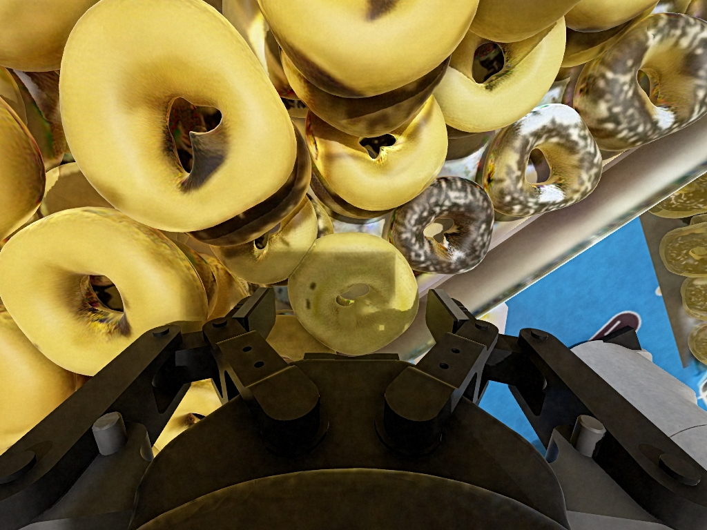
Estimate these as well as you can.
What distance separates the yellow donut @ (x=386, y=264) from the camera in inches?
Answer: 5.9 inches
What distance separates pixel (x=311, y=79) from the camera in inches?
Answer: 3.8 inches
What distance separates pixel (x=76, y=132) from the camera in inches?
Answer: 3.3 inches
